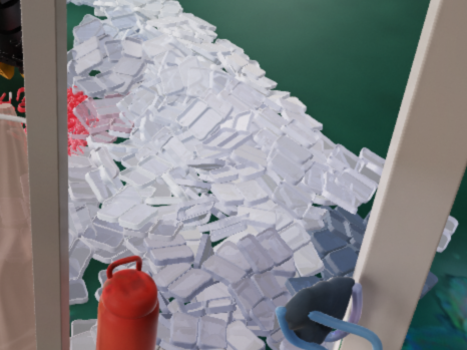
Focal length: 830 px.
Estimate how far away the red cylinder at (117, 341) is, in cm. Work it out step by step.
Real span ≈ 6.7 cm
Endpoints: (96, 340), (156, 344)
Apparent span = sqrt((156 - 96)^2 + (344 - 340)^2) = 60 px
Depth = focal length * real span / apparent span = 830 * 6.7 / 60 = 92.7 cm
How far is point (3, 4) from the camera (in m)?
1.365
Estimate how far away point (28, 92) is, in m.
0.707
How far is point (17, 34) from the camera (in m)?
1.412
